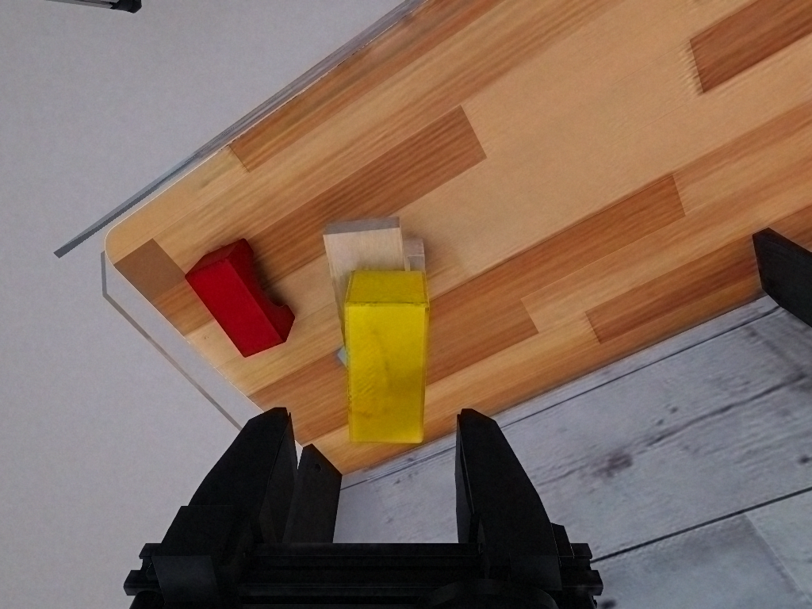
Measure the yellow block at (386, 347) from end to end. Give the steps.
Physical span ≈ 6.6 cm
Endpoints: (386, 270), (386, 443)
Span in pixels = 443 - 270 = 173 px
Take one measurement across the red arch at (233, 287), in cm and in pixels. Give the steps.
Physical span ≈ 6.5 cm
Endpoints: (211, 252), (271, 347)
Span in pixels = √((271 - 211)² + (347 - 252)²) = 112 px
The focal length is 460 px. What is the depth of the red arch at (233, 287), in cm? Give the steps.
Distance from the camera = focal length × physical span / span in pixels = 460 × 6.5 / 112 = 26.7 cm
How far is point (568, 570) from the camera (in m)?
0.10
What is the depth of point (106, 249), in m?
0.28
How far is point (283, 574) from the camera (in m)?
0.10
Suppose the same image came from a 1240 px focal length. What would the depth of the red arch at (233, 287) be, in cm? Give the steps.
Distance from the camera = focal length × physical span / span in pixels = 1240 × 6.5 / 112 = 72.0 cm
